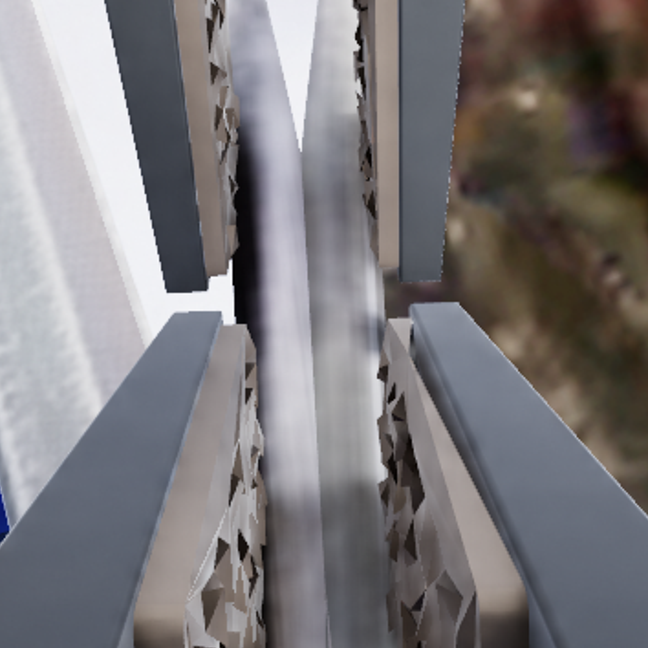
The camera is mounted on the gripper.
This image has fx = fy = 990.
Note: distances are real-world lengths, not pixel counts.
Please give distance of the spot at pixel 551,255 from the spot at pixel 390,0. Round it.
5 inches.
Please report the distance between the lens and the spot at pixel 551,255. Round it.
8 inches.
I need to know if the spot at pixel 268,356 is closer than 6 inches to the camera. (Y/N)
Y.
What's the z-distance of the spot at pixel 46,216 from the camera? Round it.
9 inches.
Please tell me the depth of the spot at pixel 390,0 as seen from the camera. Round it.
3 inches.
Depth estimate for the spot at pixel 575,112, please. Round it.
9 inches.
